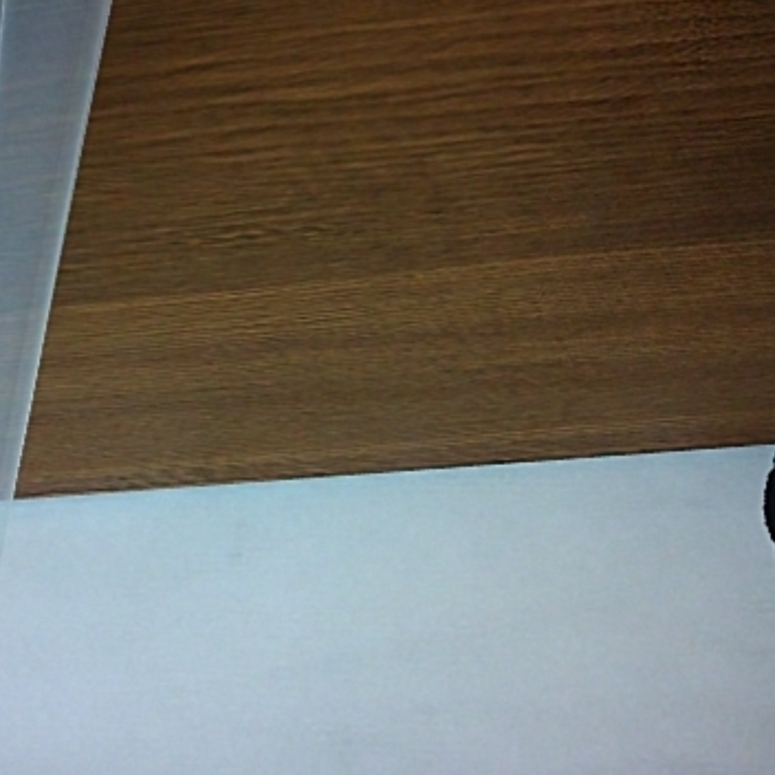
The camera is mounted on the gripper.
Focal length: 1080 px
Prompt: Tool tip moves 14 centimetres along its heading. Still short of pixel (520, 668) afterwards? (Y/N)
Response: Y.

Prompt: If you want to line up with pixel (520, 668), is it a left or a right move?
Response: Right.

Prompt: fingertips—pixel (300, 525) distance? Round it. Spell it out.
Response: Thirty-nine centimetres.

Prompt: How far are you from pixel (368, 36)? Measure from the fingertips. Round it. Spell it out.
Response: Twenty-one centimetres.

